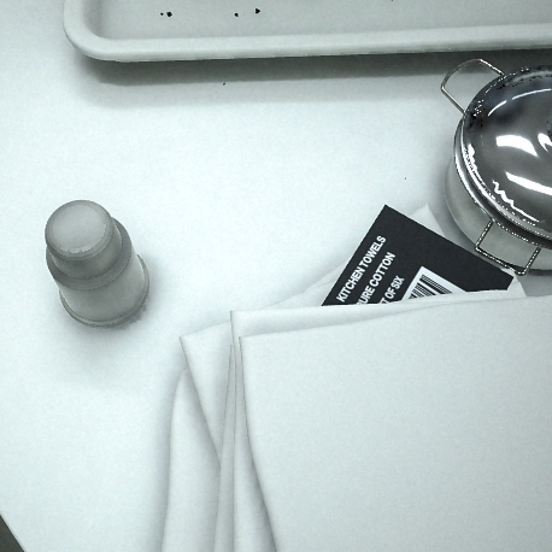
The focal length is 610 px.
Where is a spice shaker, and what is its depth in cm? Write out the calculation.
Location: (110, 298)
Edges: (60, 297), (142, 260)
Size in pixels = sqrt((142 - 60)**2 + (297 - 260)**2) = 90 px
Actual size ~ 4.2 cm
Depth = focal length * actual size / size in pixels = 610 * 4.2 / 90 = 28.5 cm
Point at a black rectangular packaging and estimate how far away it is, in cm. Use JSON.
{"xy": [414, 254], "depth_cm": 27.1}
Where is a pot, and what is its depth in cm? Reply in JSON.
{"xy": [518, 221], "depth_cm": 27.3}
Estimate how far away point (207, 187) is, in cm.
33.5
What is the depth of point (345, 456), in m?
0.200
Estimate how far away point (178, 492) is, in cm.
25.9
